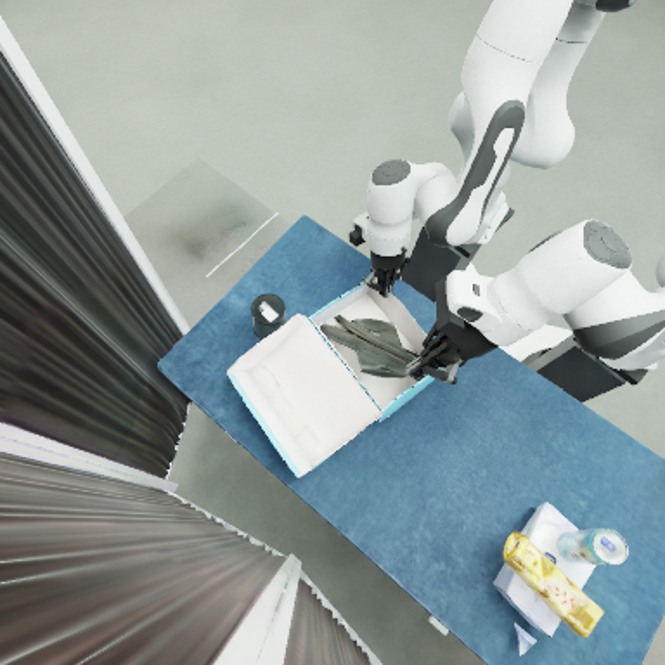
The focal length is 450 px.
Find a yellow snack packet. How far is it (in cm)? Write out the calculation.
Location: (584, 622)
Edges: (537, 595), (561, 571)
Size in the image = √((561 − 537)² + (595 − 571)²) = 34 px
True size ≈ 6.1 cm
Depth = focal length × true size ÷ size in the image = 450 × 6.1 ÷ 34 = 80.7 cm
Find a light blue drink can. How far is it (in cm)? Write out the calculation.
Location: (612, 548)
Edges: (592, 528), (592, 564)
Size in the image = 564 − 528 = 36 px
True size ≈ 6.2 cm
Depth = focal length × true size ÷ size in the image = 450 × 6.2 ÷ 36 = 77.5 cm
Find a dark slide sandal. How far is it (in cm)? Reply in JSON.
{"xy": [376, 364], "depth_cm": 101.8}
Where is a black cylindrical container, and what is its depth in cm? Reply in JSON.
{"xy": [269, 317], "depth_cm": 104.2}
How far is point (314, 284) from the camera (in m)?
1.21
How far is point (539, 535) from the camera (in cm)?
88.5
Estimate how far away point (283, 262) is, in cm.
123.4
